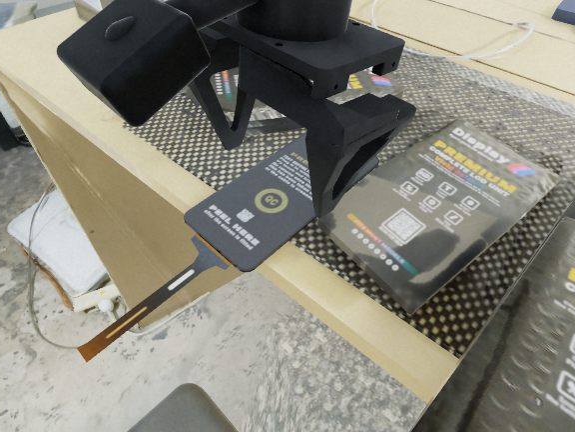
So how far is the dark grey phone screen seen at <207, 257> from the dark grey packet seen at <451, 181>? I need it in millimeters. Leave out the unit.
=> 196
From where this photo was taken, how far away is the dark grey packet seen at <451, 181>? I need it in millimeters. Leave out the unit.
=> 304
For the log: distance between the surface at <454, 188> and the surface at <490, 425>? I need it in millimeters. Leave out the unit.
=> 184
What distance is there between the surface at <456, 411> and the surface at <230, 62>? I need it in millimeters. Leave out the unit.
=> 222
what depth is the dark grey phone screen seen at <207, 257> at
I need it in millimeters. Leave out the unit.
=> 262
